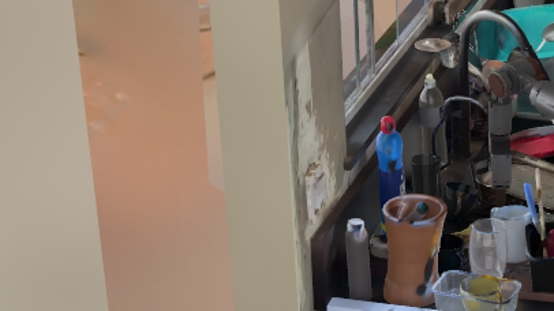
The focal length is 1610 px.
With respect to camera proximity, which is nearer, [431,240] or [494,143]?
[431,240]

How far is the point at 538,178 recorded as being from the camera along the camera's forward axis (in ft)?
11.54

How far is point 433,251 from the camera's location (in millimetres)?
3363

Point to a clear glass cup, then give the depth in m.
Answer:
[485,261], 3.380 m

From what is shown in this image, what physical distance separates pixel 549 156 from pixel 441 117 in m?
0.29

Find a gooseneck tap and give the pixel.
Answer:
(513, 27)

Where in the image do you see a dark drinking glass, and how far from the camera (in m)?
(427, 183), 3.756 m

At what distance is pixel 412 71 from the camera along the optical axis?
12.985ft

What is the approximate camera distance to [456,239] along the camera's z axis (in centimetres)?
355.1

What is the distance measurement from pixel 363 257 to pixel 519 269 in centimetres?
35.7

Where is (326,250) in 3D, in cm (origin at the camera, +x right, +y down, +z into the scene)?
(10.4, 19.8, 335.6)

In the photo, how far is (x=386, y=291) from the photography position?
3.41 meters

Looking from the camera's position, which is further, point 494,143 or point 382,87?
point 382,87

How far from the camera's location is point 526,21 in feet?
14.56

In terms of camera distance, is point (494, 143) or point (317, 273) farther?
point (494, 143)

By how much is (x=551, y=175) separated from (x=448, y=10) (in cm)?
56.8

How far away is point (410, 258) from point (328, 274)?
0.578ft

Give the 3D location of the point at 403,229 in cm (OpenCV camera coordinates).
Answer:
(26.1, 15.4, 332.4)

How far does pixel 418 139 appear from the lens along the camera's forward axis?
3952mm

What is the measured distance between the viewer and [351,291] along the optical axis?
341.8cm
